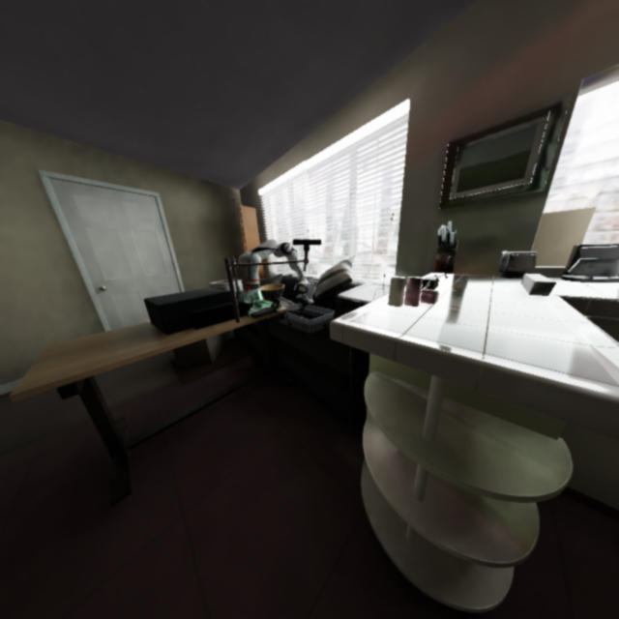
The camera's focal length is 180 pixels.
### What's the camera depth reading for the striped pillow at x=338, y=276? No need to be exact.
1.7 meters.

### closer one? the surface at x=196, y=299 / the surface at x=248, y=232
The surface at x=196, y=299.

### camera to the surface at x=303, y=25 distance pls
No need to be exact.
1.1 meters.

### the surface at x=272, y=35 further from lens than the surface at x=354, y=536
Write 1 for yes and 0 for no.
1

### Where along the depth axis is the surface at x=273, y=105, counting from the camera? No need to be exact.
1.6 meters.

